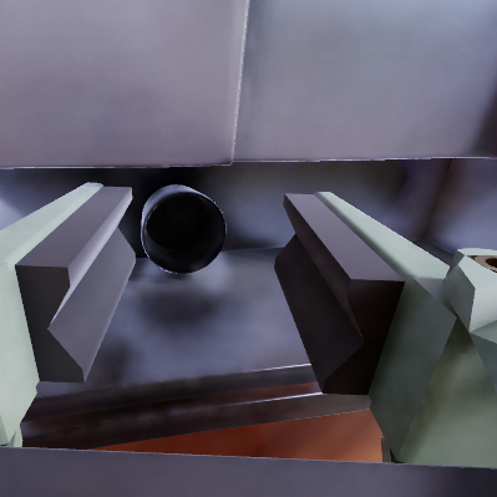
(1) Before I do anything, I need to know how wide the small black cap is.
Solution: approx. 1.2in
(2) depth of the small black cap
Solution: approx. 5.5in
